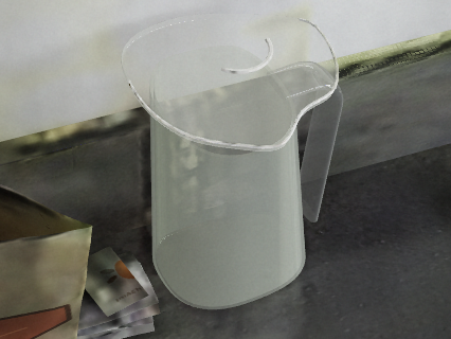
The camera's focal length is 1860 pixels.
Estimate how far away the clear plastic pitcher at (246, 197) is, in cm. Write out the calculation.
True size: about 12.0 cm
Endpoints: (151, 199), (322, 196)
Size in the image = sqrt((322 - 151)^2 + (199 - 196)^2) = 171 px
Distance = focal length * true size / size in the image = 1860 * 12.0 / 171 = 130.5 cm
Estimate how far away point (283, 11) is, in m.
1.254
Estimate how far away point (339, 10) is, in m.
1.275
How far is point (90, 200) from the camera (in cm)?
128.1
